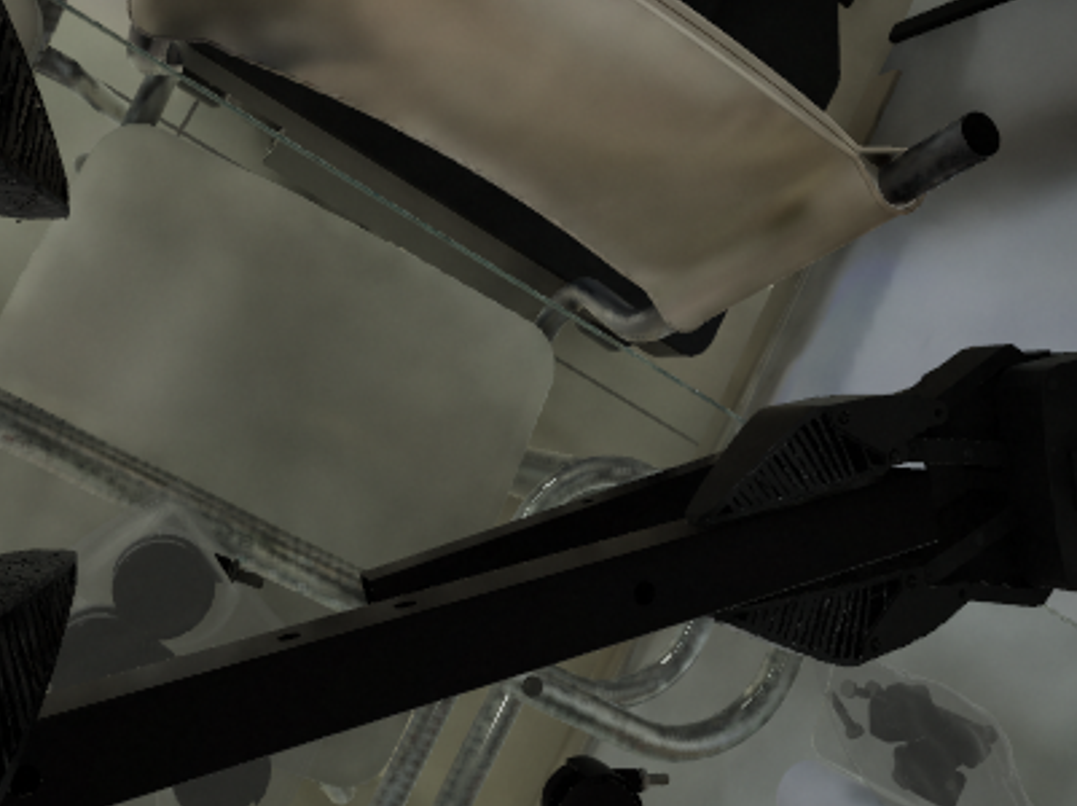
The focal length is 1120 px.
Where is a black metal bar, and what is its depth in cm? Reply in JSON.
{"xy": [280, 673], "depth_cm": 28.1}
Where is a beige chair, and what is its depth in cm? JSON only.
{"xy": [675, 194], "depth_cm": 59.4}
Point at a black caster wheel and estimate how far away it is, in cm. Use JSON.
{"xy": [611, 804], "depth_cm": 53.5}
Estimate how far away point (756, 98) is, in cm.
51.6
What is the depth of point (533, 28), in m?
0.53
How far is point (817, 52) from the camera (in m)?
1.14
